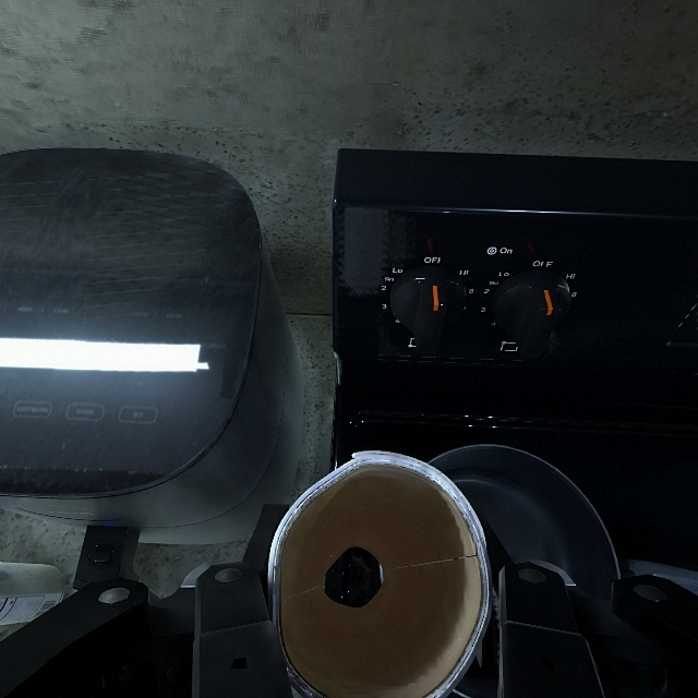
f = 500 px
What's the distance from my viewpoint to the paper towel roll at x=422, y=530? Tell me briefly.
148 millimeters or so.
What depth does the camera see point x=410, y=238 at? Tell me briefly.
Maybe 322 millimeters.
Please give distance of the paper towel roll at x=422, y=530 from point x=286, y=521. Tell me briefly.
Best guess: 61 millimeters.
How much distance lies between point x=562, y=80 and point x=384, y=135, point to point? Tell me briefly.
It's about 129 millimeters.
